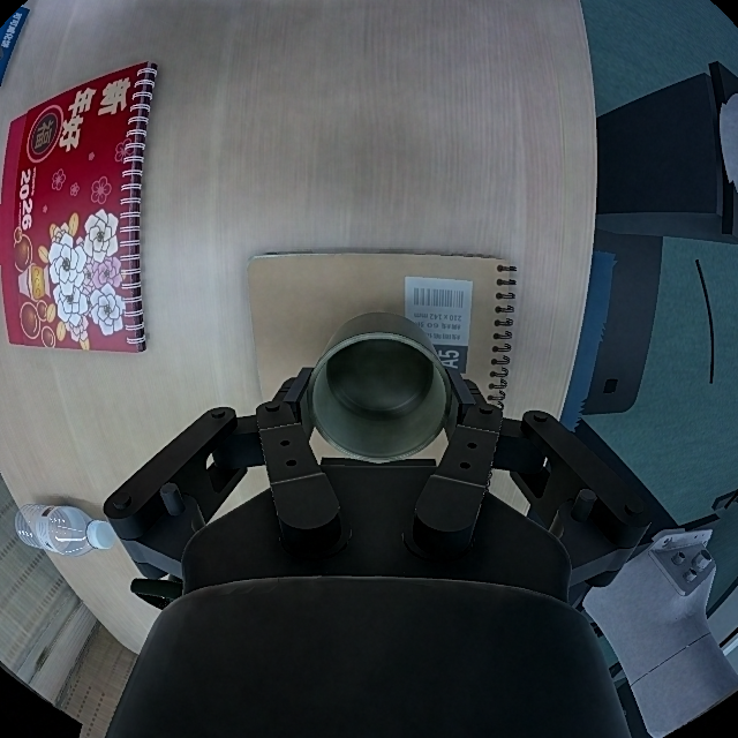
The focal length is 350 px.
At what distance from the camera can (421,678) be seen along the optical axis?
19 millimetres

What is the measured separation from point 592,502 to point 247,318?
0.200 meters

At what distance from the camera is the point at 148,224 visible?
184mm

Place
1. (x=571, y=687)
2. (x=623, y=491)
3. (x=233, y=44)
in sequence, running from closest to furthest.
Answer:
(x=571, y=687) → (x=623, y=491) → (x=233, y=44)

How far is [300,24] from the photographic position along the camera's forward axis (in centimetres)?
13.6

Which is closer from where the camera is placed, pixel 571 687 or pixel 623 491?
pixel 571 687

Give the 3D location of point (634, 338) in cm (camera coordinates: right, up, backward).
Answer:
(73.2, 8.4, -75.7)

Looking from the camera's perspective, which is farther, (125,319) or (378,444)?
(125,319)

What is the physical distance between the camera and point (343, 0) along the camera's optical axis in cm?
12.9

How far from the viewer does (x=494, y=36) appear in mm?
135

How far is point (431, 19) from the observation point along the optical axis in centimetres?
13.3

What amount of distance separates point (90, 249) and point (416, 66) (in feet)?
0.799

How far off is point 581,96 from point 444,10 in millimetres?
104

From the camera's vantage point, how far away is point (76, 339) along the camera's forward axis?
0.198 metres

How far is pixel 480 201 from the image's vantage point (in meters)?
0.178

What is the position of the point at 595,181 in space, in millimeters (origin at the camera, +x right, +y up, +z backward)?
(146, 120, -167)

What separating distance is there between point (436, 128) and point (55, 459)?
0.464m
